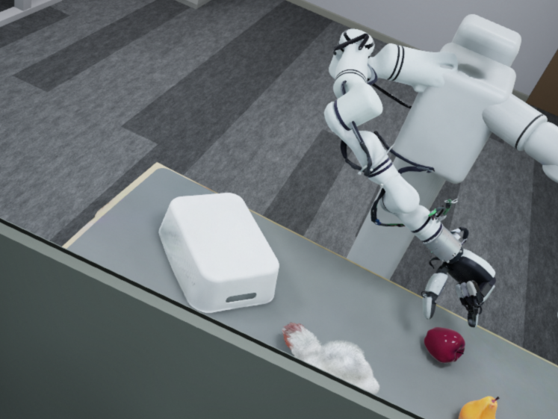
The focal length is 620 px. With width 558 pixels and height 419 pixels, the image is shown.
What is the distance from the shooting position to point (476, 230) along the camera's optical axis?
3.209 metres

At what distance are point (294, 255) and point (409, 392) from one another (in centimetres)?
41.7

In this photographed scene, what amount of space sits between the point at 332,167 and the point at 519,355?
1924 mm

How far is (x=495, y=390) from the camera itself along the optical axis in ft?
4.463

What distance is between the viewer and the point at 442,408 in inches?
50.54

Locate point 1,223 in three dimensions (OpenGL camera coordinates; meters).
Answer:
(-0.304, -0.016, -0.679)

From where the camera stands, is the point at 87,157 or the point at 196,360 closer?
the point at 196,360

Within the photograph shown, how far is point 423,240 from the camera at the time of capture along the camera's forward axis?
4.338 ft

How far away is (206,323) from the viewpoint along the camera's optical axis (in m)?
0.653

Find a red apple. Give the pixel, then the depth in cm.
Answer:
[444,349], 133.4 cm

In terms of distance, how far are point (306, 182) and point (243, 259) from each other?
6.001ft

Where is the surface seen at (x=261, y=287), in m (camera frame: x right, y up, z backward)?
(-0.038, -0.166, -1.323)

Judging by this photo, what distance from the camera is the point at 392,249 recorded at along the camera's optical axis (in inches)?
77.93

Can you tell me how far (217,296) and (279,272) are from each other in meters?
0.215

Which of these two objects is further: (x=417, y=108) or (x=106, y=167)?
(x=106, y=167)

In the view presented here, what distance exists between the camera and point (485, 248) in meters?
3.110

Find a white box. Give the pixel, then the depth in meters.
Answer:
(207, 253), 1.300 meters

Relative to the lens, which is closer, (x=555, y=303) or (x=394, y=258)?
(x=394, y=258)

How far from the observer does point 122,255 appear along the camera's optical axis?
135.9 centimetres
